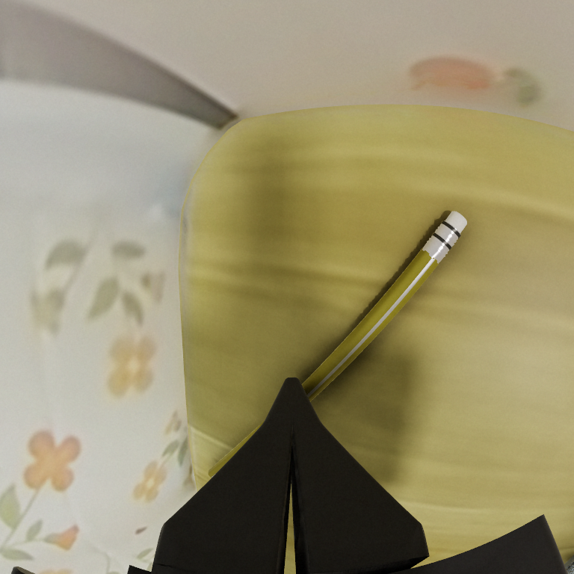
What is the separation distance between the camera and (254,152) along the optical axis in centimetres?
11.1

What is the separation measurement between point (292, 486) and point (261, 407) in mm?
51

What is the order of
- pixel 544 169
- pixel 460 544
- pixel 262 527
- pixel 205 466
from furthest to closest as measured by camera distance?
pixel 205 466
pixel 460 544
pixel 544 169
pixel 262 527

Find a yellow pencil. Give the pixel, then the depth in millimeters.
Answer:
(407,289), 85 millimeters

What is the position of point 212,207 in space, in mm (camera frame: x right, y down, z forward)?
(-34, -37, 123)

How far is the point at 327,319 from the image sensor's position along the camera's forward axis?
10.5 centimetres

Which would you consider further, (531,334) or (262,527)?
(531,334)

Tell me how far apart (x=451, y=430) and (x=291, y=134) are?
13.6cm

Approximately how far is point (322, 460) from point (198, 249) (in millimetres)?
107

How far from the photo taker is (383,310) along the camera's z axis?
3.50 inches

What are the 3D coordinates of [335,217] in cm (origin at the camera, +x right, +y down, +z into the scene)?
(1.8, -2.6, 10.0)

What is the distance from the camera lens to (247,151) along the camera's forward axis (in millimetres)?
112

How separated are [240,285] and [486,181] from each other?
0.350 ft

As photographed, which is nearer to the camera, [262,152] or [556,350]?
[556,350]

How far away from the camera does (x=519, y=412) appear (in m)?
0.07

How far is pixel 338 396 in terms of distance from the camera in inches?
4.20

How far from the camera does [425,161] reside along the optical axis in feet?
0.27

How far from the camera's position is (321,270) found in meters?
0.10
